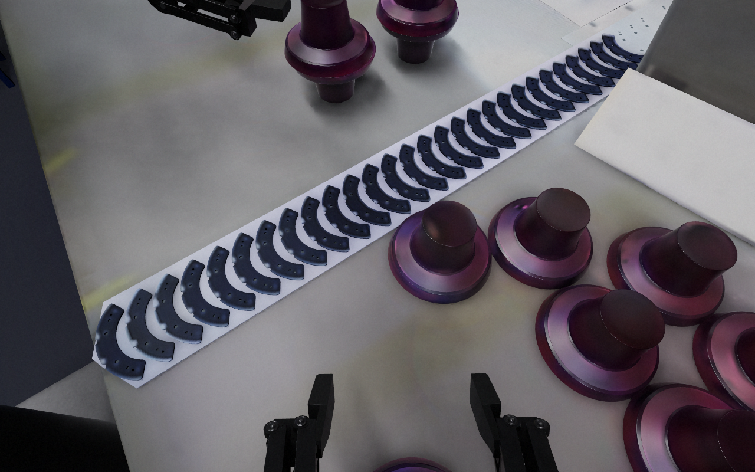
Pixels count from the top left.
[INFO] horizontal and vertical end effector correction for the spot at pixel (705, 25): Right: 20.6 centimeters; up: 17.5 centimeters
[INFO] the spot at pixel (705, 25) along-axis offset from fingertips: 14.5 centimeters
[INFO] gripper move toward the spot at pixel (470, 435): Right: 4.6 centimeters; down: 6.9 centimeters; forward: 4.6 centimeters
